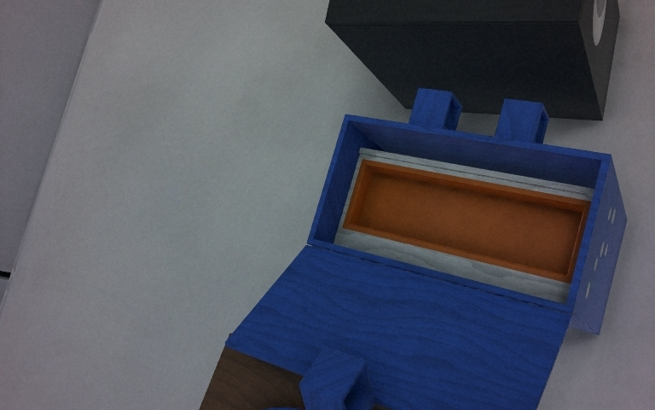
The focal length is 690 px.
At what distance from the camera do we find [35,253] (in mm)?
472

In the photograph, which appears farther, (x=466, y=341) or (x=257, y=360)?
(x=257, y=360)

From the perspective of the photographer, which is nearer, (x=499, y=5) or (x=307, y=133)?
(x=499, y=5)

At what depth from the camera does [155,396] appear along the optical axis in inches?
15.75

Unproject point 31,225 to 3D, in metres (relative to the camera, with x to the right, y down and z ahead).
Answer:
(-0.208, 0.014, 0.480)

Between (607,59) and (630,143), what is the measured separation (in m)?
0.040

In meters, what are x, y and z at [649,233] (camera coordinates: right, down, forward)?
(0.143, 0.013, 0.305)

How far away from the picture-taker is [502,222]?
0.262m

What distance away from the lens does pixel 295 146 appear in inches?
15.70

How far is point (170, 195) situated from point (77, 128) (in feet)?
0.342

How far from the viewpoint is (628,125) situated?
320mm

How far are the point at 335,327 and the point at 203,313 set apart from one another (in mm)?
187

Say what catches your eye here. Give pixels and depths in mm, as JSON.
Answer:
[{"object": "blue box", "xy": [415, 297], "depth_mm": 235}]

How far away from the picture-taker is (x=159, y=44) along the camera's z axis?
467 mm

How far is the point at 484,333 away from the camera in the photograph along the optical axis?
218 millimetres

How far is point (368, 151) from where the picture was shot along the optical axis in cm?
28.3

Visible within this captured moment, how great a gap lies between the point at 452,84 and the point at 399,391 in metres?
0.166

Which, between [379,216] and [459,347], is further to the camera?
[379,216]
